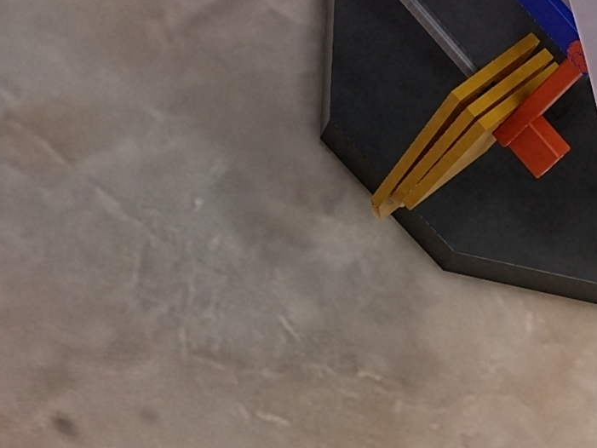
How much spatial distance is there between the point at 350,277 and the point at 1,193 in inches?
4.82

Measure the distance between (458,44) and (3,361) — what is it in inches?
6.88

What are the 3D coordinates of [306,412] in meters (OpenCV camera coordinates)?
(0.003, 0.062, 0.747)

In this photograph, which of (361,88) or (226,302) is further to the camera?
(361,88)

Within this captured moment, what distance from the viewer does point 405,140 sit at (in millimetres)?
813

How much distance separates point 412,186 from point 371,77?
0.363 ft

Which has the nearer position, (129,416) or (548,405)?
(129,416)

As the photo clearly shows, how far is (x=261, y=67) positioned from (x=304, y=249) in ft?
0.262

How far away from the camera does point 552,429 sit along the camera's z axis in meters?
0.772

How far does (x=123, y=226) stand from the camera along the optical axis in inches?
30.28

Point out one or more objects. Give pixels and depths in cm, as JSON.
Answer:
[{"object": "short yellow tag", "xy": [463, 148], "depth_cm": 70.0}]

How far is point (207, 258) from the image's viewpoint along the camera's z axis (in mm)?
772

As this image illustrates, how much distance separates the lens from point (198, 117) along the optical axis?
807 millimetres

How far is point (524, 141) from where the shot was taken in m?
0.707

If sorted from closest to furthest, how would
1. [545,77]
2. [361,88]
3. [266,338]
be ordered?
1. [545,77]
2. [266,338]
3. [361,88]

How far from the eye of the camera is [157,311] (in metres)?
0.753

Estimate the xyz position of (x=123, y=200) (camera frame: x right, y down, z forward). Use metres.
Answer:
(-0.059, -0.008, 0.776)

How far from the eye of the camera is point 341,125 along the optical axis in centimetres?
80.8
